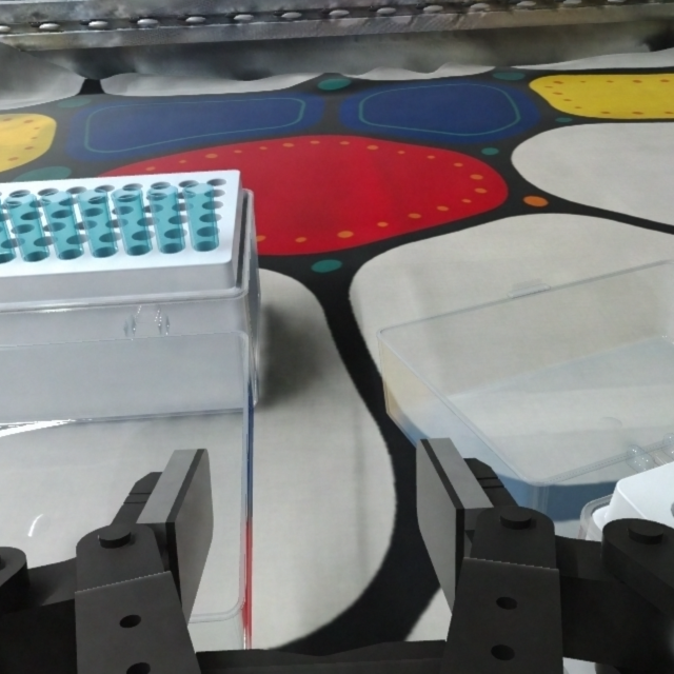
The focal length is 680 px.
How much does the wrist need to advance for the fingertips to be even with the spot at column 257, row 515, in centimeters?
In the pointing direction, the distance still to close between the jaws and the spot at column 257, row 515 is 4.6 cm.
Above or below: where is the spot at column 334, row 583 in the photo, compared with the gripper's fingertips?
In the photo, the spot at column 334, row 583 is below the gripper's fingertips.
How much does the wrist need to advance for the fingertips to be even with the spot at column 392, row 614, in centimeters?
In the pointing direction, the distance still to close between the jaws and the spot at column 392, row 614 is 1.4 cm.
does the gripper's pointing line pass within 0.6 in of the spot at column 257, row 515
no
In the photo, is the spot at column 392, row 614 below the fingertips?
Yes.
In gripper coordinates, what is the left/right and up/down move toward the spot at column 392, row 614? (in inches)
The alignment correction needed for the spot at column 392, row 614 in the gripper frame is 0.8 in to the right and 1.6 in down.
